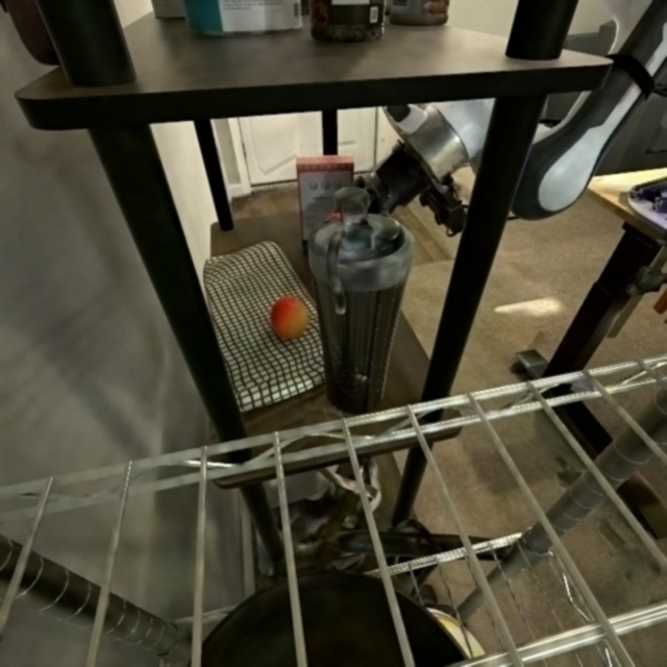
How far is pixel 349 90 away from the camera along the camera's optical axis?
6.83 inches

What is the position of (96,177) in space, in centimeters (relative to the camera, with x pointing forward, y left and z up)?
(48.9, 30.9, 20.3)

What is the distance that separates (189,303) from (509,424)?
124.2cm

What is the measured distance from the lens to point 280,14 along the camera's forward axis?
0.305m

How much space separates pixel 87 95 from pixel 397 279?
228 mm

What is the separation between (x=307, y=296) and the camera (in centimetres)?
61.0

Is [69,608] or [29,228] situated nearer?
[69,608]

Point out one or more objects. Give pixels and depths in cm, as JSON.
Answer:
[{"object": "tumbler", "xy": [364, 316], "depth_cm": 33.0}]

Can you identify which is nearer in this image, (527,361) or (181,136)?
(181,136)

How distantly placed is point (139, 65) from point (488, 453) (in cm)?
124.8

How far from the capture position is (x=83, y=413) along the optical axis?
359 millimetres

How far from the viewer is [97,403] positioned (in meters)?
0.387

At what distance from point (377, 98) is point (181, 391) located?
2.059 feet

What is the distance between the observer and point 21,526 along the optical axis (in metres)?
0.258

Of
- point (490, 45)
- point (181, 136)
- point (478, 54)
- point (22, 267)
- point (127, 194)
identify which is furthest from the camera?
point (181, 136)

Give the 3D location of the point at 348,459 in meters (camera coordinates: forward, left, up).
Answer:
(0.416, -0.017, -0.139)

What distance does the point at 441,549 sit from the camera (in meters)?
0.484

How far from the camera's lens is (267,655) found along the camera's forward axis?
329 millimetres
